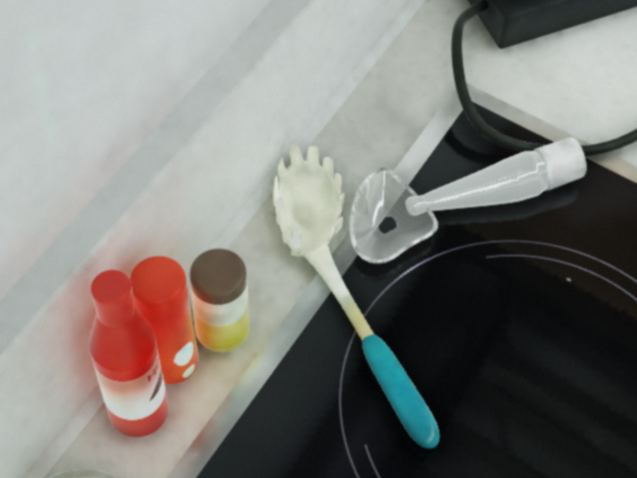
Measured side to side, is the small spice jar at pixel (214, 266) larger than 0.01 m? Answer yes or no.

yes

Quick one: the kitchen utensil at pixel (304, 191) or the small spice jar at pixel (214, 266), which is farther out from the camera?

kitchen utensil

